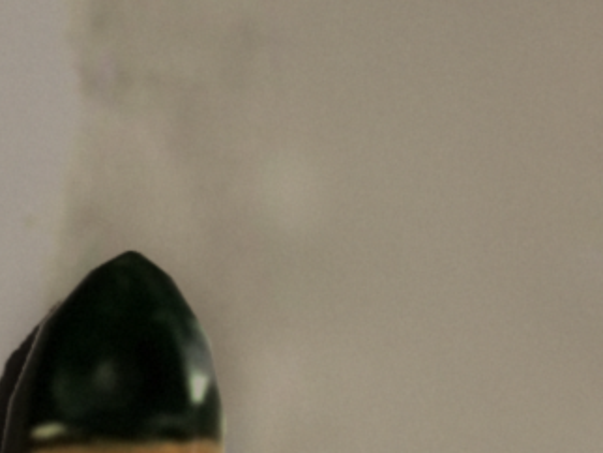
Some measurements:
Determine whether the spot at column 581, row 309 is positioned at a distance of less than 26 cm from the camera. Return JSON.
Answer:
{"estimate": true}
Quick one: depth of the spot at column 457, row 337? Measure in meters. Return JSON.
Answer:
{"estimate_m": 0.200}
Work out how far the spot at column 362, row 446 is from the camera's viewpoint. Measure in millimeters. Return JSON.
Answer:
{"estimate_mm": 188}
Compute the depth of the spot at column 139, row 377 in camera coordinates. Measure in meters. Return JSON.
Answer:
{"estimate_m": 0.169}
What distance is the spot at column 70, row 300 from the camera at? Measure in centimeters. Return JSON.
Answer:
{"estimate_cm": 17.7}
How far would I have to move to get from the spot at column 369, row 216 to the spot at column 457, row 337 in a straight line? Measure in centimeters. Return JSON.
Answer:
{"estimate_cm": 2.9}
